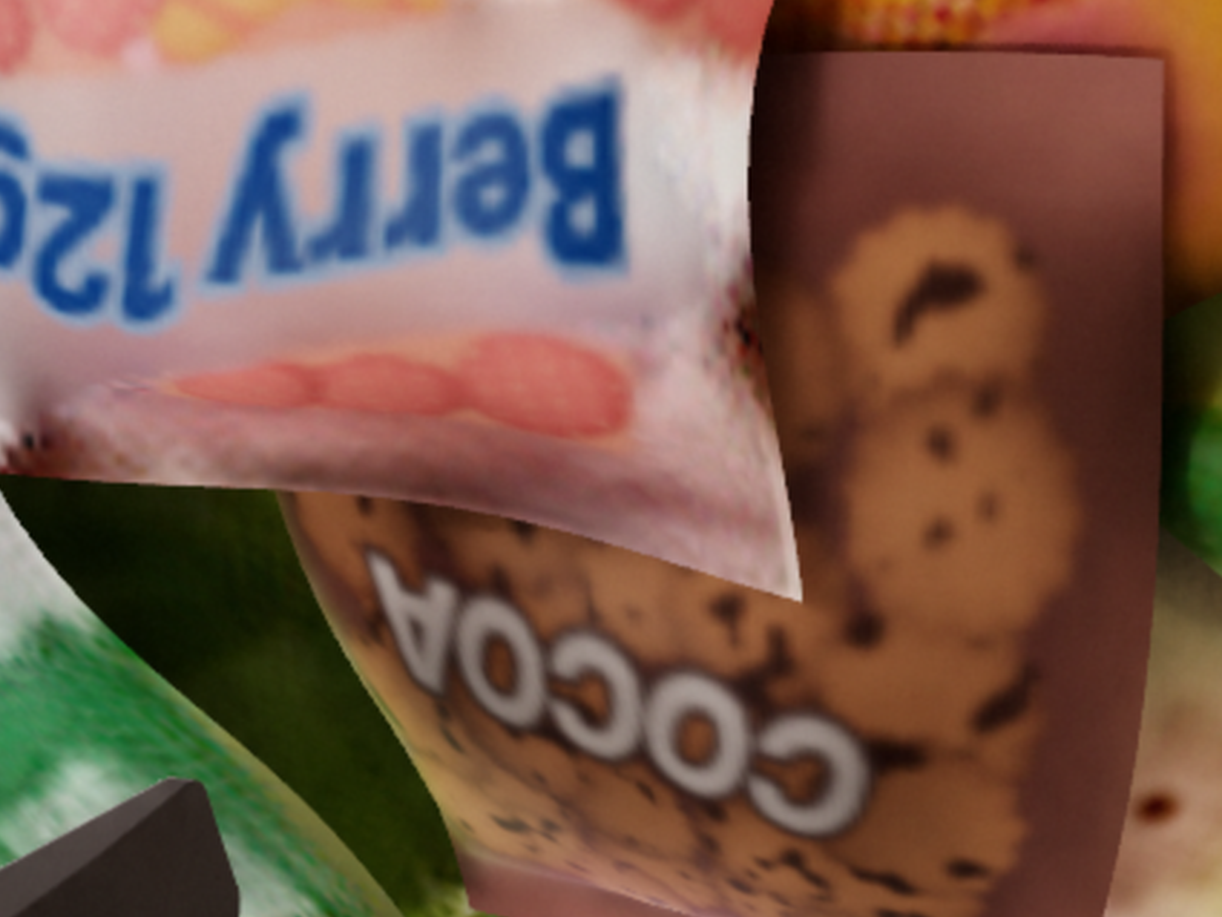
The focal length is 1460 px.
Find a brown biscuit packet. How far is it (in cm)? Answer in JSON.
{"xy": [1010, 478], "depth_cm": 12.3}
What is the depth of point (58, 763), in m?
0.133
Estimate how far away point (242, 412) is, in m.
0.114
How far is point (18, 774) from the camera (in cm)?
13.3
